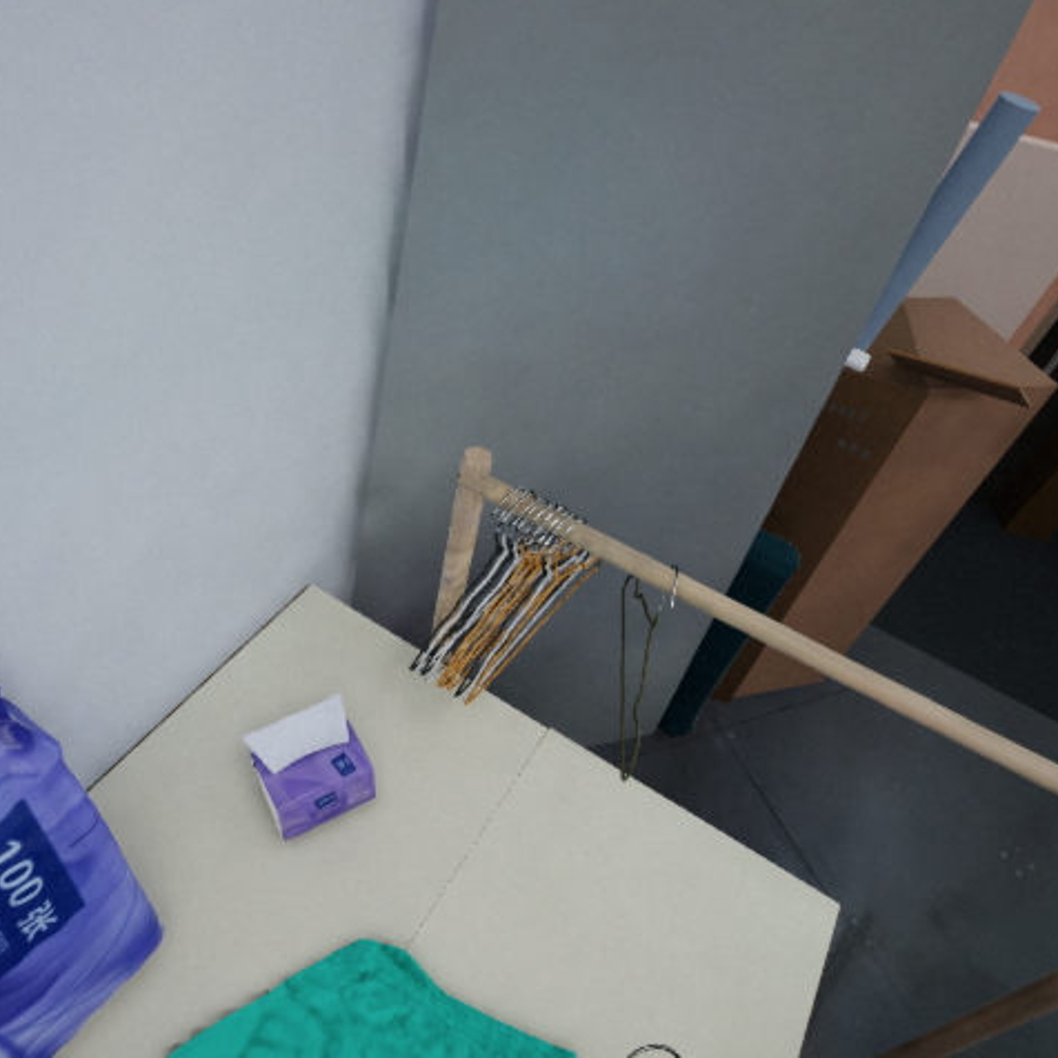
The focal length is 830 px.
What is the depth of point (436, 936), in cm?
89.1
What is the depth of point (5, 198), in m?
0.52
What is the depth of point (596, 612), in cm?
156.0
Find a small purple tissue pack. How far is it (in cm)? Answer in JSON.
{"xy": [334, 772], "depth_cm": 93.8}
